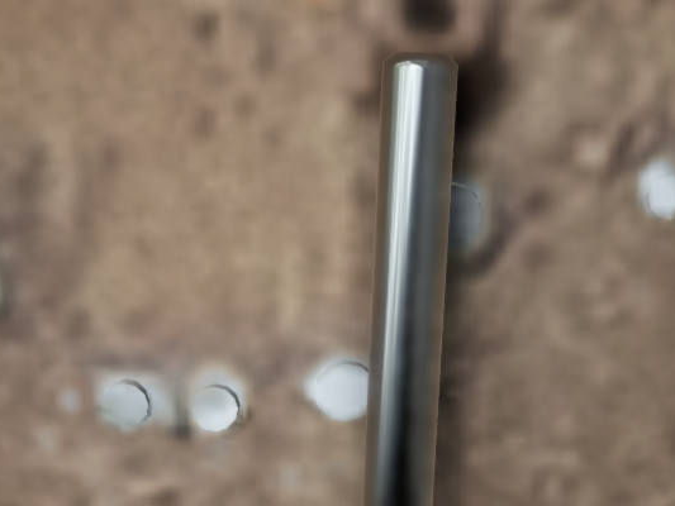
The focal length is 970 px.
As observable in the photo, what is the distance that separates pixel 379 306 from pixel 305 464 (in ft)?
0.08

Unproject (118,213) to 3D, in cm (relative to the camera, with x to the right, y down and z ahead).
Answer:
(-2.4, -0.4, 10.4)

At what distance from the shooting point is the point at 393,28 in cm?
9.7

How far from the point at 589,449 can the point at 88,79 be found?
6.8 centimetres

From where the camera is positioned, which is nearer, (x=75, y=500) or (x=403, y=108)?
(x=403, y=108)

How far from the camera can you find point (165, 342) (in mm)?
108

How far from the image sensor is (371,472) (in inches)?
3.87

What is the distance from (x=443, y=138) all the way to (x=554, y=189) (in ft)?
0.05

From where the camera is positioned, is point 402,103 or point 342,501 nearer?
point 402,103

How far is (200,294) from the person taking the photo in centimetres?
10.6

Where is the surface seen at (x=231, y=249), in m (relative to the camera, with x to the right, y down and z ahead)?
(-0.011, 0.000, 0.104)

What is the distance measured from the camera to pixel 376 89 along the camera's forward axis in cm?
9.8

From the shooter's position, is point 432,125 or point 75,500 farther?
point 75,500

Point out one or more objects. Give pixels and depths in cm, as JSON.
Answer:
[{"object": "metal rod", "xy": [410, 143], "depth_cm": 9.2}]

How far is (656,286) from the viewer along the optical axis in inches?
4.10

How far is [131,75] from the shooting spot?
0.326ft

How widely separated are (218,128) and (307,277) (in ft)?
0.06

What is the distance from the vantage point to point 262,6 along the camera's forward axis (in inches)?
3.80
